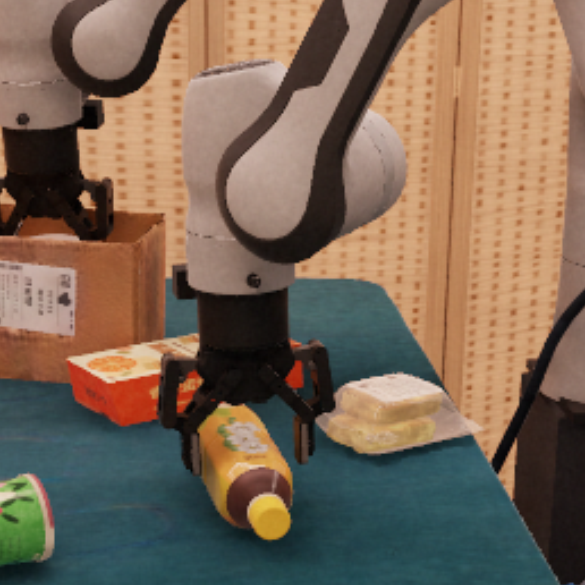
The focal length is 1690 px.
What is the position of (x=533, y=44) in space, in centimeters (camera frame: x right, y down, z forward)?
(36.9, -37.7, 259.6)

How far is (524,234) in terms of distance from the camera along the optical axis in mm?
2681

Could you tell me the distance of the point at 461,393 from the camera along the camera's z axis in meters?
2.686

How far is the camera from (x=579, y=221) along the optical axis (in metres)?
1.656

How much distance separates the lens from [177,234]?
2.529 meters

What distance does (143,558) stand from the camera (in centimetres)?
133.2

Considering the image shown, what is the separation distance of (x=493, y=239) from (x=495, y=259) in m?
0.035

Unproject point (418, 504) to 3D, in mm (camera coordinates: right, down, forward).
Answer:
(108, 183, 1443)

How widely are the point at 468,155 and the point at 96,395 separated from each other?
1.097 meters

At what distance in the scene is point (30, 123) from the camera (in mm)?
1685

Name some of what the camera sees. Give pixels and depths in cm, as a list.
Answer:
- packaged food [404,418]: 154.9 cm

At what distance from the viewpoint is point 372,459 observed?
5.063ft

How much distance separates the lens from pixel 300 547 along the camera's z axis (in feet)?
4.448
